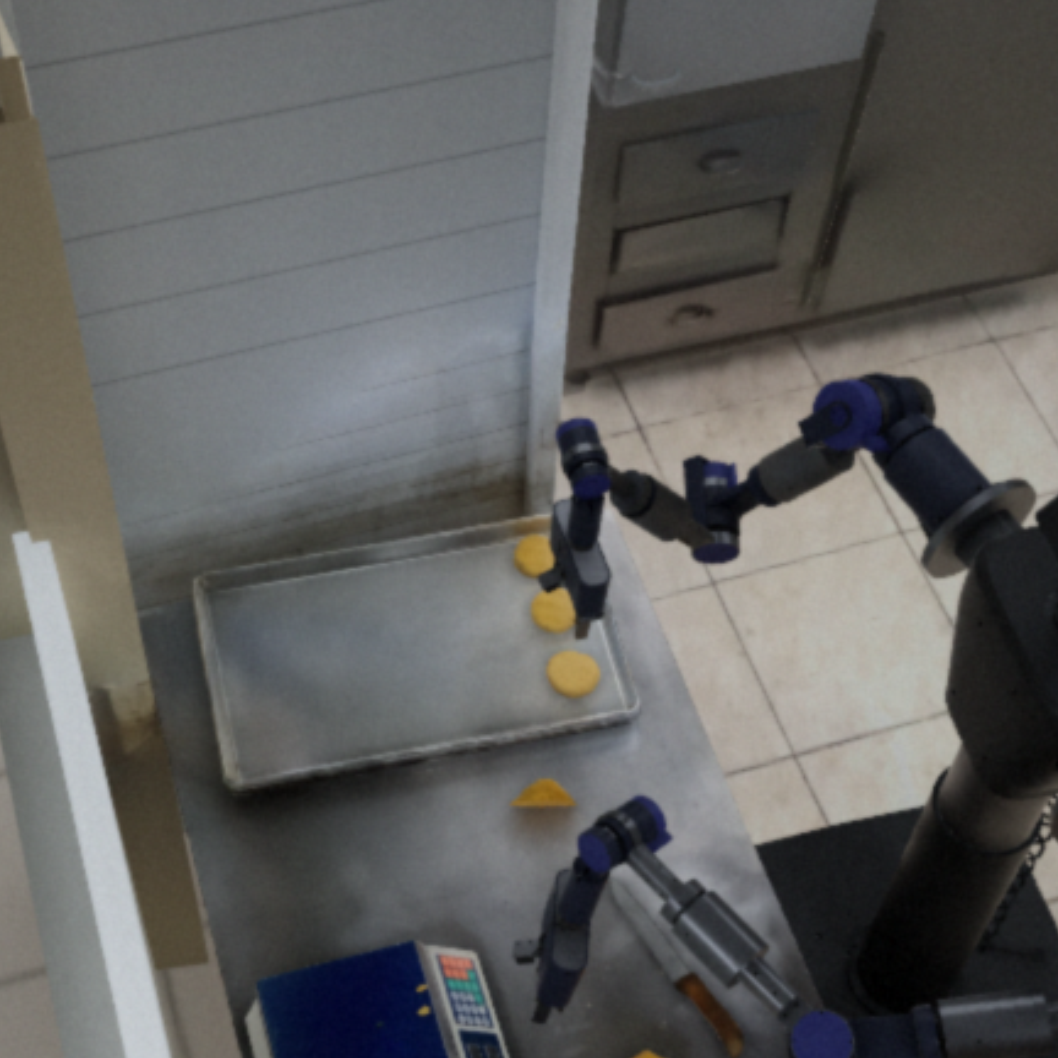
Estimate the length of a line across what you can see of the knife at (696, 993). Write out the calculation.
True span ≈ 29.3 cm
Endpoints: (612, 889), (742, 1050)
Span in pixels = sqrt((742 - 612)^2 + (1050 - 889)^2) = 207 px
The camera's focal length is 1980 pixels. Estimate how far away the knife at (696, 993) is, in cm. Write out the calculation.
Distance from the camera = focal length * true span / span in pixels = 1980 * 29.3 / 207 = 280.3 cm
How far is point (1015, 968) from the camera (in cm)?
330.3
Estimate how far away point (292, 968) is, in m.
2.77
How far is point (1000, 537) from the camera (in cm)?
249.0
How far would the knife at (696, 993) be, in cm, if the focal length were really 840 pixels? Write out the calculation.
Distance from the camera = focal length * true span / span in pixels = 840 * 29.3 / 207 = 118.9 cm
